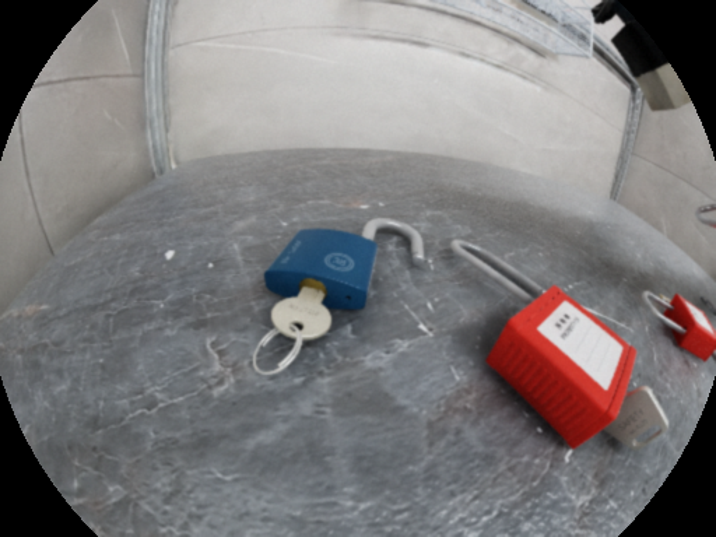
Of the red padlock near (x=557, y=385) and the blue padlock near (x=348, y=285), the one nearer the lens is the red padlock.
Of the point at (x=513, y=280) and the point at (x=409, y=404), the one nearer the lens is the point at (x=409, y=404).
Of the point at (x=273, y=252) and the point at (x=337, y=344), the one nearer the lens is the point at (x=337, y=344).
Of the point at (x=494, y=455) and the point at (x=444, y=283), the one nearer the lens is the point at (x=494, y=455).
